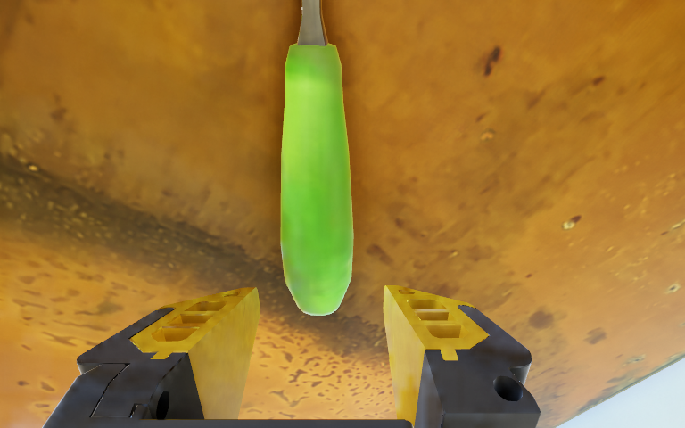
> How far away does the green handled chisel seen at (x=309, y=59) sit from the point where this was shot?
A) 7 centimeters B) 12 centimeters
B
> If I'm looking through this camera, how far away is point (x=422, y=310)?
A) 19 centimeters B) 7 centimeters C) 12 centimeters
C
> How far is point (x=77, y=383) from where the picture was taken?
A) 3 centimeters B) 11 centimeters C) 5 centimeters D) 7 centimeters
D
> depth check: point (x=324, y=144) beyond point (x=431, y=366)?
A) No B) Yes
B
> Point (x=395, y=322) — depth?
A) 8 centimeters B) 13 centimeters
B
